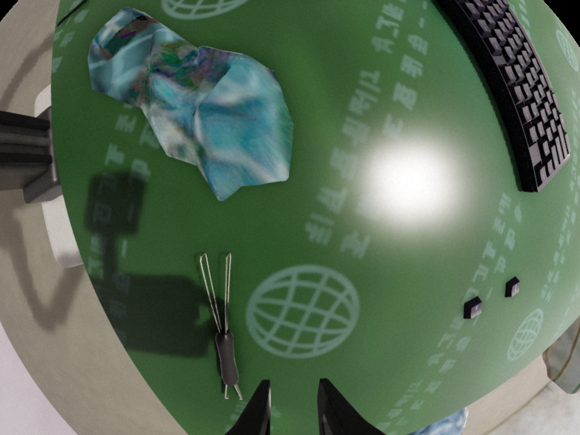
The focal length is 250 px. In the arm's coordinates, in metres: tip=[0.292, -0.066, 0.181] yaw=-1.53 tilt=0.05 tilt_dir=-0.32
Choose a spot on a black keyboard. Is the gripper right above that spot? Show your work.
Black keyboard: pixel (526, 114)
Going straight down, the gripper lands at: (286, 302)
Error right in the picture: about 0.207 m
Error up in the picture: about 0.160 m
Picture right, in the arm's axes = (cos(yaw), sin(yaw)) = (cos(-1.53), sin(-1.53)) = (0.041, -0.999)
Picture up, in the arm's axes = (-sin(yaw), cos(yaw)) = (0.999, 0.041)
Move = error right * picture right + error up * picture up = 0.207 * (0.041, -0.999) + 0.160 * (0.999, 0.041) = (0.168, -0.200) m
Target = tip + move = (0.292, -0.066) + (0.168, -0.200) = (0.460, -0.266) m
Distance to move = sqrt(0.168^2 + (-0.200)^2) = 0.261 m
Lined up (within 0.02 m)? 0.261 >= 0.02, so no
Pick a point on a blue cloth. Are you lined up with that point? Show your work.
Blue cloth: pixel (180, 86)
Going straight down, the gripper lands at: (286, 302)
Error right in the picture: about -0.071 m
Error up in the picture: about 0.150 m
Picture right, in the arm's axes = (cos(yaw), sin(yaw)) = (cos(-1.53), sin(-1.53)) = (0.041, -0.999)
Picture up, in the arm's axes = (-sin(yaw), cos(yaw)) = (0.999, 0.041)
Move = error right * picture right + error up * picture up = -0.071 * (0.041, -0.999) + 0.150 * (0.999, 0.041) = (0.147, 0.077) m
Target = tip + move = (0.292, -0.066) + (0.147, 0.077) = (0.439, 0.011) m
Distance to move = sqrt(0.147^2 + 0.077^2) = 0.166 m
Lined up (within 0.02 m)? 0.166 >= 0.02, so no
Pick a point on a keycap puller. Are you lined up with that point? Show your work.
Keycap puller: pixel (229, 366)
Going straight down, the gripper lands at: (286, 302)
Error right in the picture: about -0.044 m
Error up in the picture: about -0.050 m
Picture right, in the arm's axes = (cos(yaw), sin(yaw)) = (cos(-1.53), sin(-1.53)) = (0.041, -0.999)
Picture up, in the arm's axes = (-sin(yaw), cos(yaw)) = (0.999, 0.041)
Move = error right * picture right + error up * picture up = -0.044 * (0.041, -0.999) + (-0.050) * (0.999, 0.041) = (-0.052, 0.042) m
Target = tip + move = (0.292, -0.066) + (-0.052, 0.042) = (0.240, -0.024) m
Distance to move = sqrt((-0.052)^2 + 0.042^2) = 0.067 m
Lined up (within 0.02 m)? 0.067 >= 0.02, so no
